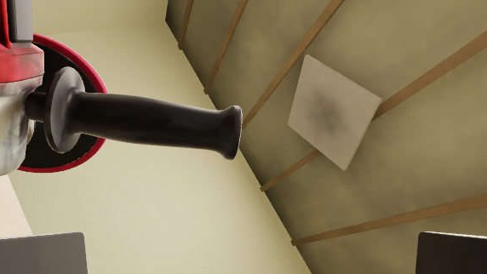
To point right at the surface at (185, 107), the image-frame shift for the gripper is up.
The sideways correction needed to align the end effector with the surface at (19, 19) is 11.7 cm left.
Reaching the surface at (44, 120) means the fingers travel 10.7 cm left, 3.6 cm up and 6.6 cm forward.
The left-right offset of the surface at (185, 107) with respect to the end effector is 4.5 cm left.
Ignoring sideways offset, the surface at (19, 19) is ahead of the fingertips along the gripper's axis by 7.0 cm.
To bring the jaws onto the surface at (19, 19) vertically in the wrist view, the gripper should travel 8.6 cm up.
